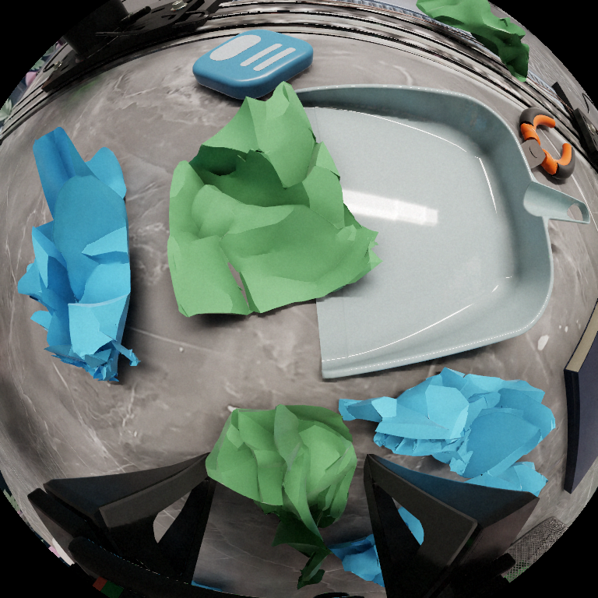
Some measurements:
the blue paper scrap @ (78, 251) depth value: 0.059 m
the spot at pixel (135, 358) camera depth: 0.071 m
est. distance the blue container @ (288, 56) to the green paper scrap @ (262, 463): 0.187 m
